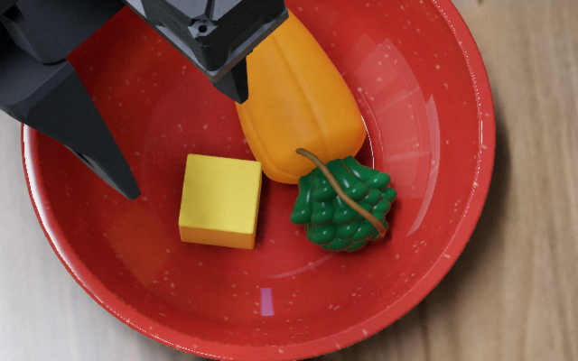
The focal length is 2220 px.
Find the depth of the orange toy vegetable at [343, 195].
A: 109 cm B: 77 cm C: 54 cm
=> B
What's the z-distance of pixel [384, 134] from the camera?
A: 39 cm B: 18 cm C: 82 cm D: 9 cm
=> C
Estimate how far from the lens the yellow block at [222, 187] is.
A: 111 cm B: 79 cm
=> B
Let me know the depth of pixel [532, 8].
A: 84 cm B: 45 cm
=> A
Estimate the distance that separates the orange toy vegetable at [343, 195] and the yellow block at [222, 187].
A: 5 cm B: 3 cm C: 2 cm D: 7 cm
=> A
